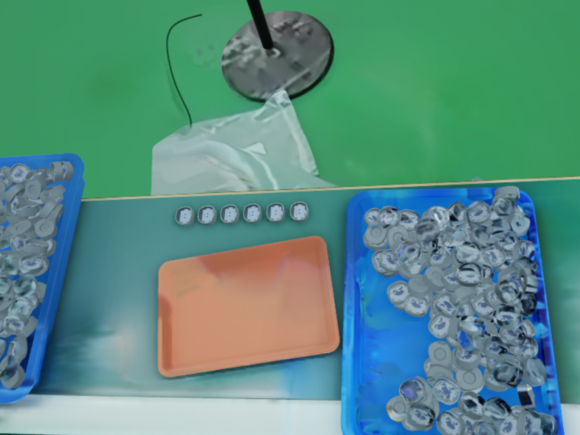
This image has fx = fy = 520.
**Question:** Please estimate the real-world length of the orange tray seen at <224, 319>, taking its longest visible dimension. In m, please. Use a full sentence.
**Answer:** Judging from the image, the orange tray seen at <224, 319> is about 0.240 m long.

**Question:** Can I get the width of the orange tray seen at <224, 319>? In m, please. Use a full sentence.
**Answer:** The orange tray seen at <224, 319> is roughly 0.158 m across.

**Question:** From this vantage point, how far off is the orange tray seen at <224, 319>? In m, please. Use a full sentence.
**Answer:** The orange tray seen at <224, 319> sits 0.706 m from the camera.

